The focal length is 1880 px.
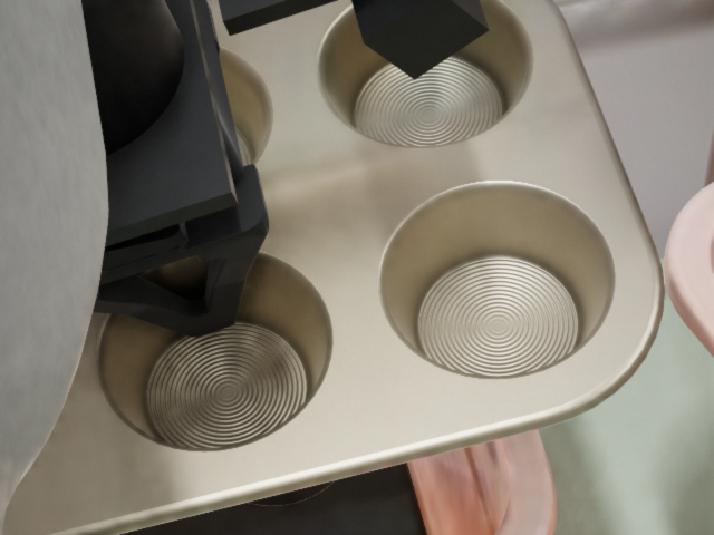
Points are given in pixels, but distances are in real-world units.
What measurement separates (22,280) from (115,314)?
225mm

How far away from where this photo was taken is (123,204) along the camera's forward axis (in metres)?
0.463

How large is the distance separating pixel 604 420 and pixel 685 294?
0.181 meters

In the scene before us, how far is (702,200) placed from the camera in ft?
2.050

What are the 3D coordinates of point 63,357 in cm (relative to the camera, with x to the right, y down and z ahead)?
(-5.2, 1.6, 33.2)

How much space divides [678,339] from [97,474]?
354 millimetres

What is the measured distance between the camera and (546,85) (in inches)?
22.45

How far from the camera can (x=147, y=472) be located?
509 mm

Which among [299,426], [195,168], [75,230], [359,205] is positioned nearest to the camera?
[75,230]

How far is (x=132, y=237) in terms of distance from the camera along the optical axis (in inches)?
18.27

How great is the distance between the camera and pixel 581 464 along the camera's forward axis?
766mm

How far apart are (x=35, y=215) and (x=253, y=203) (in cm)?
17.0

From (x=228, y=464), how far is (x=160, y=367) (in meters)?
0.060

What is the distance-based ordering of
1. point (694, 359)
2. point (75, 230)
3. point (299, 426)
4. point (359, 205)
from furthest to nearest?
point (694, 359)
point (359, 205)
point (299, 426)
point (75, 230)

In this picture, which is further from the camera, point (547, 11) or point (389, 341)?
point (547, 11)

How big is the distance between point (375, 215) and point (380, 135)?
57mm

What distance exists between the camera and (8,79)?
1.044 feet

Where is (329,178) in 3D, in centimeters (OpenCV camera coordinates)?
(-0.8, -2.6, 55.8)

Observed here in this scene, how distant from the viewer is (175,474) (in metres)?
0.508

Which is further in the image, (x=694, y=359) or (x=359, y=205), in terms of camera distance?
(x=694, y=359)

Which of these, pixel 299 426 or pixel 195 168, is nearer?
pixel 195 168

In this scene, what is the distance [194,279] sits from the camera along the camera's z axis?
55.3 cm

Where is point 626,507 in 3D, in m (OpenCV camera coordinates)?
(0.108, 0.097, 0.754)
